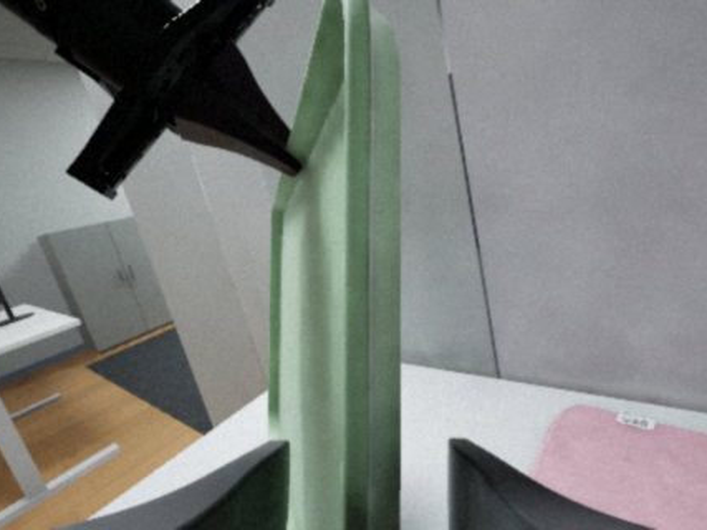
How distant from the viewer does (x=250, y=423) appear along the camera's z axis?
58.2cm

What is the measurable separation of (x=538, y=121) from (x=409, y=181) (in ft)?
0.597

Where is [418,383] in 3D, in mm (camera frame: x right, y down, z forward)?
(102, 184, 570)

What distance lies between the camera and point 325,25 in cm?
11.5

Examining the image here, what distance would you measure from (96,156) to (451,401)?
18.78 inches

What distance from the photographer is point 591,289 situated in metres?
0.427

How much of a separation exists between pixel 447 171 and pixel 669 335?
32.0 centimetres

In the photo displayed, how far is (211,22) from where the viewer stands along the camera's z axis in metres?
0.212

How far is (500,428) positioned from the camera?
0.435 meters

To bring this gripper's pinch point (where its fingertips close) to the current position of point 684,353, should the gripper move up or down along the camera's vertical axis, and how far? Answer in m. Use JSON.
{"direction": "down", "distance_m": 0.044}

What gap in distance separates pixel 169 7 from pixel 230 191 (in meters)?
0.713

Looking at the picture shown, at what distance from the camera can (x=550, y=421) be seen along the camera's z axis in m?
0.424

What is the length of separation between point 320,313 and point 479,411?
38.4 centimetres

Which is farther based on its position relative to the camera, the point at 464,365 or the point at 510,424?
the point at 464,365

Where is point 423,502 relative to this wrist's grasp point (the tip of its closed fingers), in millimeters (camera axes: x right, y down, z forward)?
(66, 184, 269)

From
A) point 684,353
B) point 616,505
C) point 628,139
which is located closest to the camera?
point 616,505

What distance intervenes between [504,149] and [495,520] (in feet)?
1.467

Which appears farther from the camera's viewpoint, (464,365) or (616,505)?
(464,365)

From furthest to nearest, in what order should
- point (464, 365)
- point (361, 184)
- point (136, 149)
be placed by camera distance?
point (464, 365) → point (136, 149) → point (361, 184)

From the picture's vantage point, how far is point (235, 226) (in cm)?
93.7

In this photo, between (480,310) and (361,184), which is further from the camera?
(480,310)

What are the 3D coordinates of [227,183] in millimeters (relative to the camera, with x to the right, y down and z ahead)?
(-291, -192, 886)

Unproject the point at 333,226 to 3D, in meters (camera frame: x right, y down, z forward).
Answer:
(-0.008, -0.016, 0.152)

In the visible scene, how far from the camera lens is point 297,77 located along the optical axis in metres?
0.596

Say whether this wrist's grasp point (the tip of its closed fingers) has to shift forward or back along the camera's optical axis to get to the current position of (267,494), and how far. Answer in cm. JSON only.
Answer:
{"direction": "back", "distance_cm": 1.8}

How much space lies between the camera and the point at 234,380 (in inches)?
50.36

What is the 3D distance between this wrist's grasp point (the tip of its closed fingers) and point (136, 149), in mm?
205
